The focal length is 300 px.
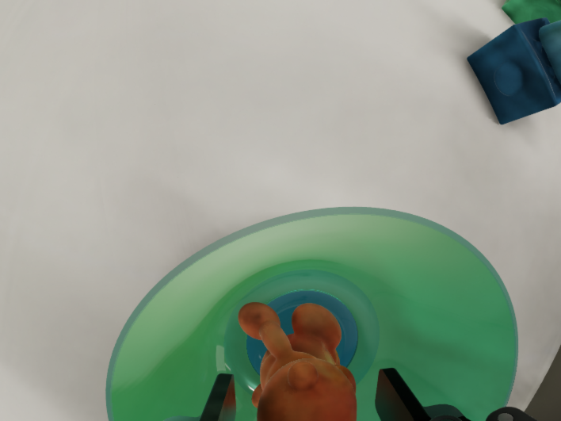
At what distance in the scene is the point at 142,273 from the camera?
152mm

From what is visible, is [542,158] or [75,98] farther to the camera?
[542,158]

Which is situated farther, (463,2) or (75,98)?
(463,2)

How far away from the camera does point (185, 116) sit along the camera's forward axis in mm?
153

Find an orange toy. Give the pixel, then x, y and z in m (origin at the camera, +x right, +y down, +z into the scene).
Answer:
(306, 398), at (0.008, 0.058, 0.080)

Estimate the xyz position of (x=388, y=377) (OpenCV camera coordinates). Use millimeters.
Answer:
(40, 62, 95)

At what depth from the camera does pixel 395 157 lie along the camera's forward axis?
162 millimetres

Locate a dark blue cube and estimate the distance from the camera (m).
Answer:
(521, 59), 0.124 m

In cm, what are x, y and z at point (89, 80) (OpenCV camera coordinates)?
(-11.8, -8.0, 14.8)

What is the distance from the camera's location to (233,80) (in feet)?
0.509

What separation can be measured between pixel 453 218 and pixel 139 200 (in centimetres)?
18.5

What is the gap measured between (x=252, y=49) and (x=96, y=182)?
0.118 meters

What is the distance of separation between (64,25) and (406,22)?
0.239 meters

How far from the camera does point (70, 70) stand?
0.481ft

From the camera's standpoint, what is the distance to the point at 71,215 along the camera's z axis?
148 mm

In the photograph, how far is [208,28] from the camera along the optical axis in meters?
0.154

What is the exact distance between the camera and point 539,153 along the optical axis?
173 mm

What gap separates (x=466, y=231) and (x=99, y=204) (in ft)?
0.730
